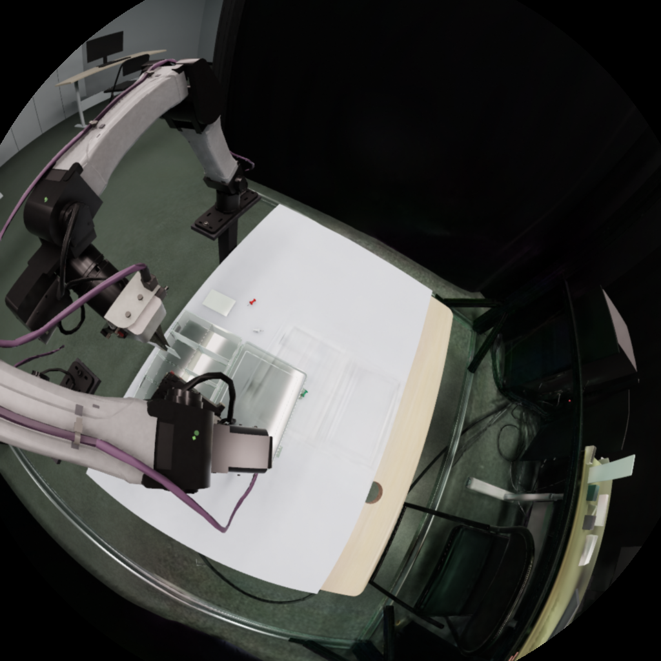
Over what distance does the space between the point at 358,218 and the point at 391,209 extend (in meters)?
0.221

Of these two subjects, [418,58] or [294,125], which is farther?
[294,125]

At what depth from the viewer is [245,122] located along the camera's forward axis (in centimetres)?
113.4

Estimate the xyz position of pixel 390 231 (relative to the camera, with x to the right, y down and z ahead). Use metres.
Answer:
(0.354, -0.587, 1.446)

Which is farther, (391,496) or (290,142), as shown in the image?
(290,142)

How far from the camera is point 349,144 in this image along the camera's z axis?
3.580 feet

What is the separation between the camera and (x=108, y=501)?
24.94 inches

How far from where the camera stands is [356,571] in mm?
368

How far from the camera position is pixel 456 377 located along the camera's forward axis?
1406 millimetres

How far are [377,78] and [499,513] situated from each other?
2451 mm

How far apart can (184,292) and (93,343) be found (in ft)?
1.775

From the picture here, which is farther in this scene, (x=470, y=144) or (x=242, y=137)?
(x=242, y=137)

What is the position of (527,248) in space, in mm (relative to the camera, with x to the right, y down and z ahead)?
(1163, -485, 1181)

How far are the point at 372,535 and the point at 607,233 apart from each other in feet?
4.738

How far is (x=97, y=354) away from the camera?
0.867m

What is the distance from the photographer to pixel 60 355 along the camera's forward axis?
780mm

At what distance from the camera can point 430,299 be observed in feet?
2.367
